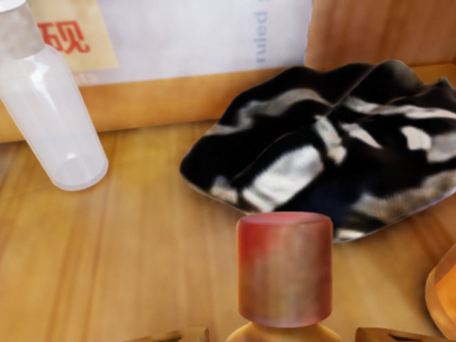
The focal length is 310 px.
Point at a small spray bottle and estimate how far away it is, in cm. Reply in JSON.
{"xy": [64, 151], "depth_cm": 14.3}
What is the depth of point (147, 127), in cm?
19.8
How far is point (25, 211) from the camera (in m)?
0.156
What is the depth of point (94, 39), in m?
0.153
